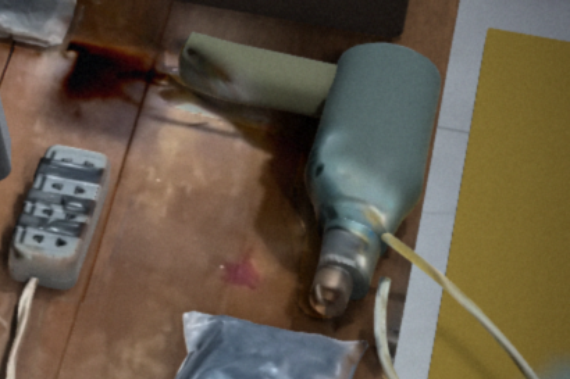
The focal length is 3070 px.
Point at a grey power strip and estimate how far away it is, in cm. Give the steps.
Location: (46, 229)
Edges: (22, 204), (95, 229)
Apparent span = sqrt((95 - 22)^2 + (229 - 204)^2) = 77 px
Actual span ≈ 5.5 cm
Depth = focal length * actual span / apparent span = 3070 * 5.5 / 77 = 219.3 cm
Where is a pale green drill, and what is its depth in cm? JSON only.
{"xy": [371, 190], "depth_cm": 218.3}
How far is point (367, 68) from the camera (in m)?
2.278
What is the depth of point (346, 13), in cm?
239.7
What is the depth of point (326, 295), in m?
2.134
